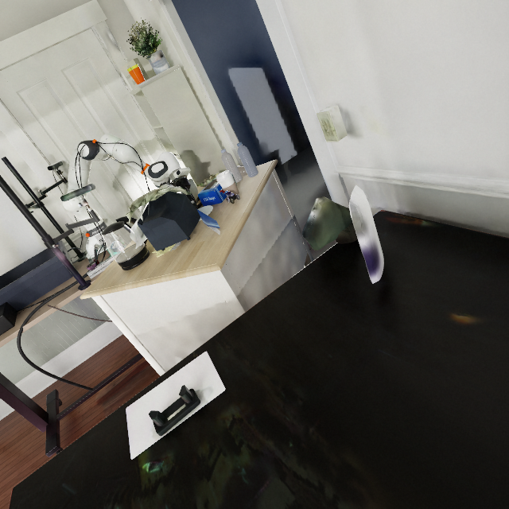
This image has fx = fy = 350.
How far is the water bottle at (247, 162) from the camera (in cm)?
188.2
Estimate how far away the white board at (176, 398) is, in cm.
96.3
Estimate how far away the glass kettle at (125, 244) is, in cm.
161.0
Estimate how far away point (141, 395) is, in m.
1.110
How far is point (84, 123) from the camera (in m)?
2.567
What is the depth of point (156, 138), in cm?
280.8
